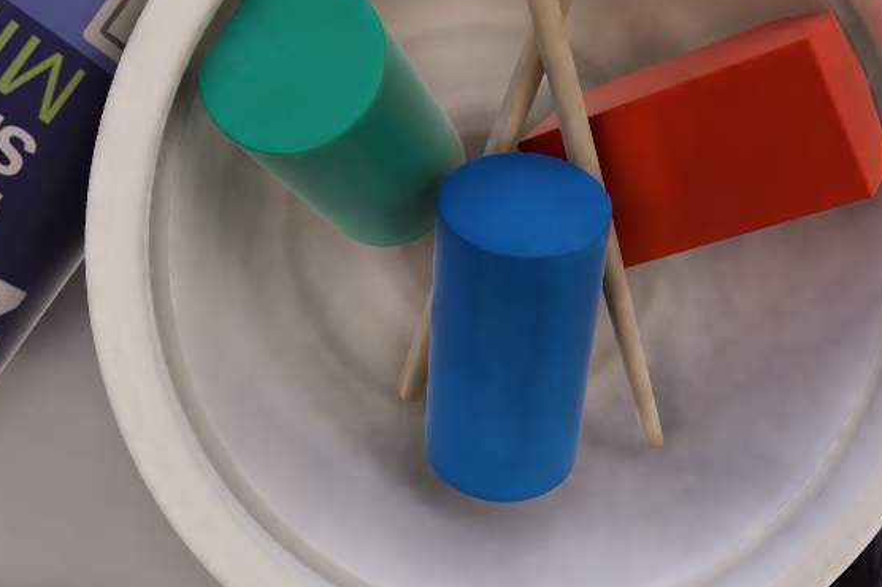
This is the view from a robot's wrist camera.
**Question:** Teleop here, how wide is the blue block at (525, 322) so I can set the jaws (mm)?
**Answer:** around 29 millimetres

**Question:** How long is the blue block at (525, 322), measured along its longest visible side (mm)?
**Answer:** around 65 millimetres

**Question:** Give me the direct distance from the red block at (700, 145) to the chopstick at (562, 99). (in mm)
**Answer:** around 26 millimetres

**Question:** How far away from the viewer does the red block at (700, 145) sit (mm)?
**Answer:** around 246 millimetres

